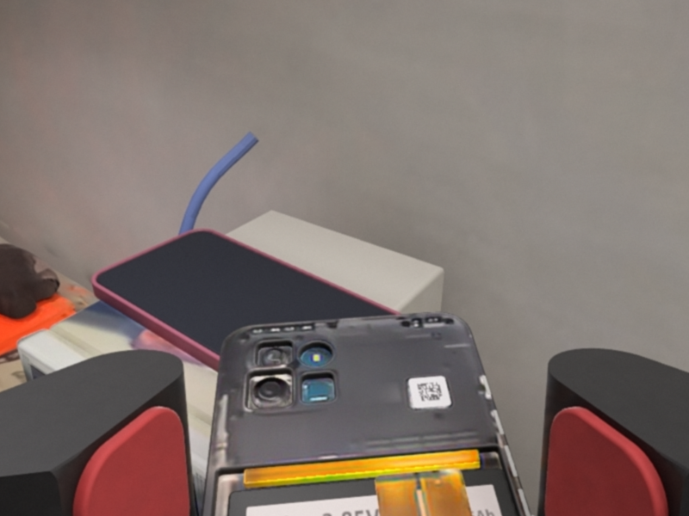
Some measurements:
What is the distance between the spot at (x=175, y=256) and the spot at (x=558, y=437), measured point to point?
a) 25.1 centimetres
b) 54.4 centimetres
a
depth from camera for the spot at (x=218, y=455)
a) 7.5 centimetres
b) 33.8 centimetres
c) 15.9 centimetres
c
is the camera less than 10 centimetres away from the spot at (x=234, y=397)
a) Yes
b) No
b
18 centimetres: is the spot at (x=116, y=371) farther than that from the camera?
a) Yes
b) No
b
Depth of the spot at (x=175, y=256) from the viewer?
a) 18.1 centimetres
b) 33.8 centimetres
b
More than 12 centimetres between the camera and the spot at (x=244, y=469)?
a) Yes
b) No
a
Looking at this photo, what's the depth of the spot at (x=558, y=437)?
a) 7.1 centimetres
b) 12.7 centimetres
b
